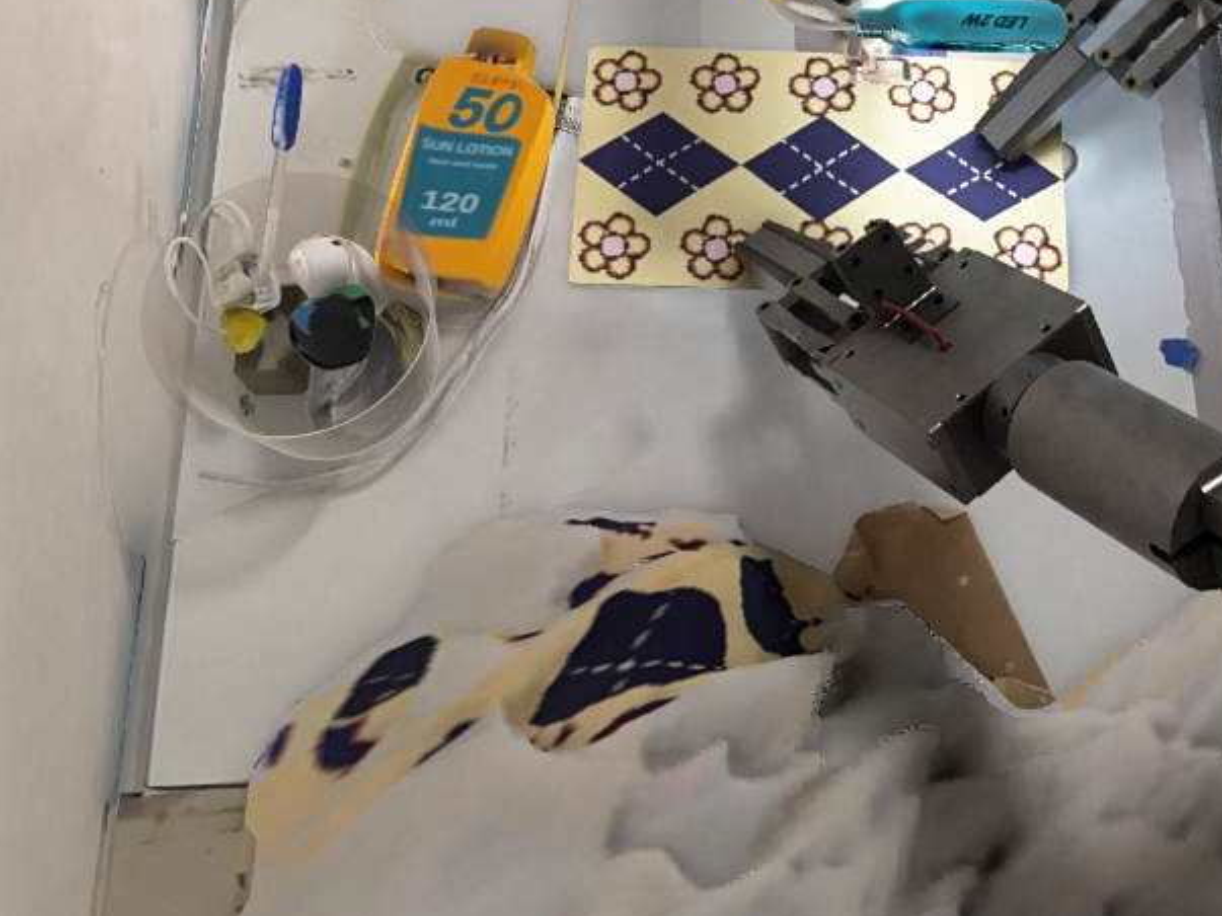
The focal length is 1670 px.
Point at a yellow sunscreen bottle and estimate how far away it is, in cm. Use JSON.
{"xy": [448, 155], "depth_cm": 80.0}
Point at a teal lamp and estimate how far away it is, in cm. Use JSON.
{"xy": [1010, 25], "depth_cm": 70.5}
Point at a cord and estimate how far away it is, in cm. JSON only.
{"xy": [485, 341], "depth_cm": 78.1}
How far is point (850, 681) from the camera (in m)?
0.71
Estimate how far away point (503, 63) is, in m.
0.82
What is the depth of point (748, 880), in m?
0.66
